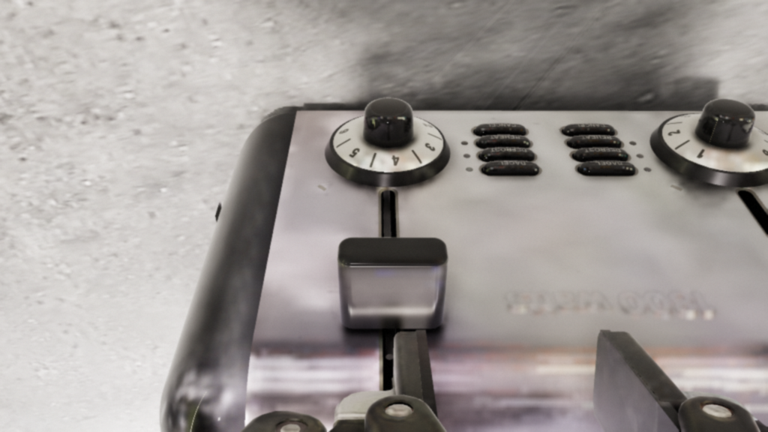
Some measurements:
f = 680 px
Prompt: The point at [703, 285]: how far in front of the fingers, along the direction the hand points?
[A] 3.9 inches
[B] 2.3 inches
Response: [B] 2.3 inches

Prompt: Which is closer to the gripper's jaws: the point at [655, 148], or the point at [741, 46]?
[A] the point at [741, 46]
[B] the point at [655, 148]
Response: [B] the point at [655, 148]

Prompt: Does the extended centerline of the gripper come within 1 inch of the point at [703, 285]?
[A] Yes
[B] No
Response: [B] No

